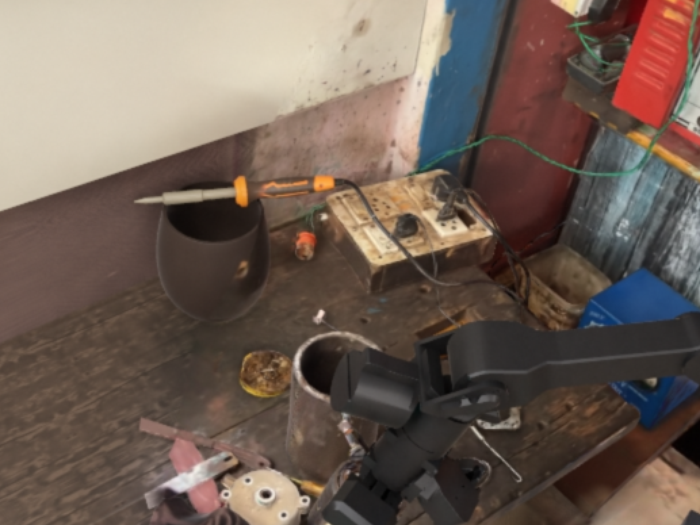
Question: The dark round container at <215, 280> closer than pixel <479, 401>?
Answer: no

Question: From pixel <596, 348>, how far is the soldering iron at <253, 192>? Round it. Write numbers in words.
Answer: fifty-nine centimetres

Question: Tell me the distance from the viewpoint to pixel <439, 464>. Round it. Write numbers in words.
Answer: eighty-nine centimetres

